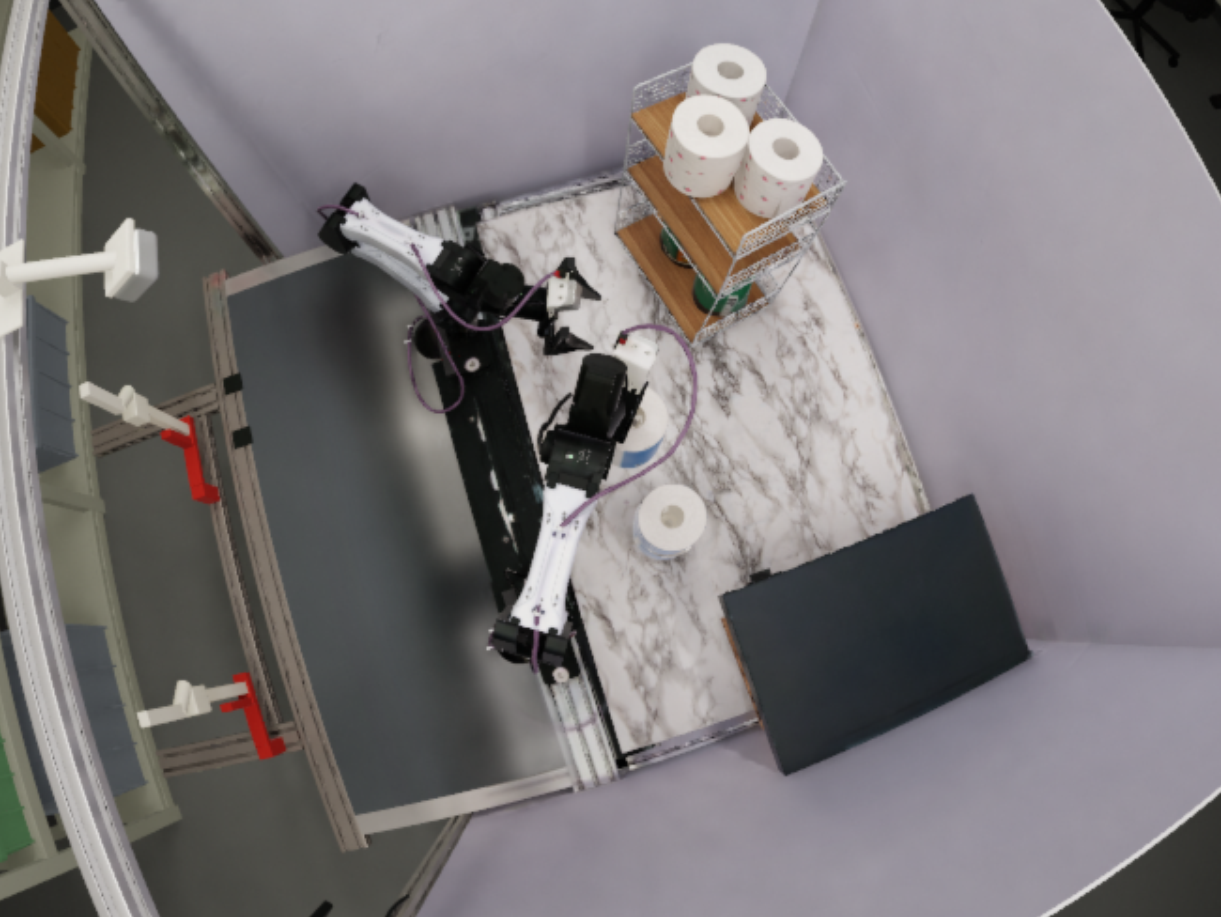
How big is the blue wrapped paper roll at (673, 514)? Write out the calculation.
Actual size ≈ 12.0 cm
Edges: (644, 544), (696, 492)
Apparent size = √((696 - 644)² + (544 - 492)²) = 74 px
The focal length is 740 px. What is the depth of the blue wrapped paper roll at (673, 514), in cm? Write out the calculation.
Distance = focal length × actual size / apparent size = 740 × 12.0 / 74 = 120.0 cm
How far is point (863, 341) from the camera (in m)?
1.505
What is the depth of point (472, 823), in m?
1.208
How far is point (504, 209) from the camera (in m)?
1.555
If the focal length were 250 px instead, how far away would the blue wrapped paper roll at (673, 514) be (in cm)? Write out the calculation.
Distance = focal length × actual size / apparent size = 250 × 12.0 / 74 = 40.5 cm
